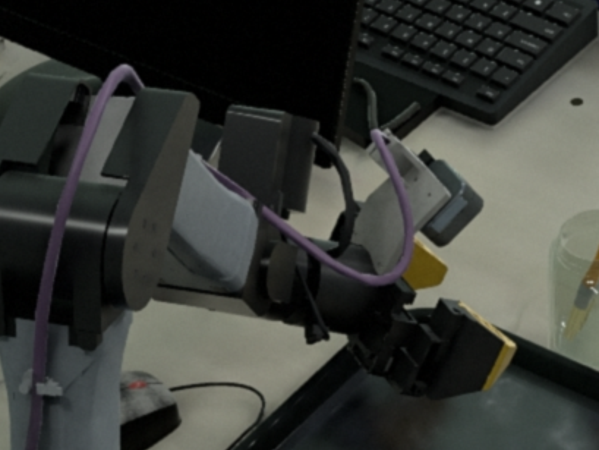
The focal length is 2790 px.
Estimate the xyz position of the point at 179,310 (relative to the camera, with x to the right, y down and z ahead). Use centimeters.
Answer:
(-8.4, 6.0, 195.7)

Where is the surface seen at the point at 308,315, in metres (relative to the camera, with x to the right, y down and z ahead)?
(0.005, 0.057, 1.742)

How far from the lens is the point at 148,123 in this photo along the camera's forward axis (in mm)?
1431

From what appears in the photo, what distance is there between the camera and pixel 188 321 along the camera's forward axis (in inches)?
76.64

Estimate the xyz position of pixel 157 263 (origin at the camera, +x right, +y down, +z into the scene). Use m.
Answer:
(-0.073, 0.020, 1.435)

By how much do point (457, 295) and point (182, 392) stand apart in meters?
0.207

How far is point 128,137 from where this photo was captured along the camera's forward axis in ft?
4.681

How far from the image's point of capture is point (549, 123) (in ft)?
6.849

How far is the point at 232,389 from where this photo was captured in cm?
188.9

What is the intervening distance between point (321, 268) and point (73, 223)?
0.365m

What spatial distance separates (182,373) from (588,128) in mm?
384

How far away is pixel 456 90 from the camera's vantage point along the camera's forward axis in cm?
210.6

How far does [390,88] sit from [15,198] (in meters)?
0.745

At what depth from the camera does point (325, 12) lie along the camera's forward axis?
1.895m

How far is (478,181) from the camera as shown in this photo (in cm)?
204.2

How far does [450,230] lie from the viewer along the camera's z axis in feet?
5.740
